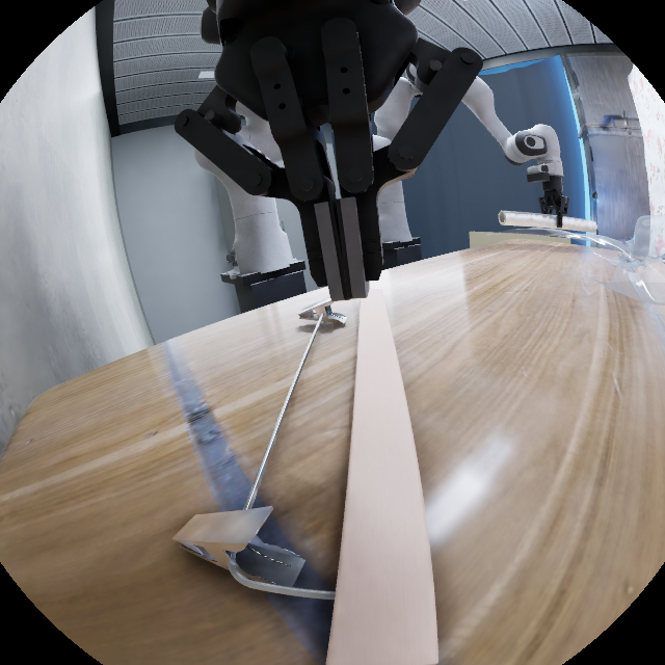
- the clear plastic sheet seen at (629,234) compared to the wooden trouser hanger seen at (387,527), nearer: The wooden trouser hanger
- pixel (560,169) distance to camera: 557mm
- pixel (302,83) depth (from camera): 71mm
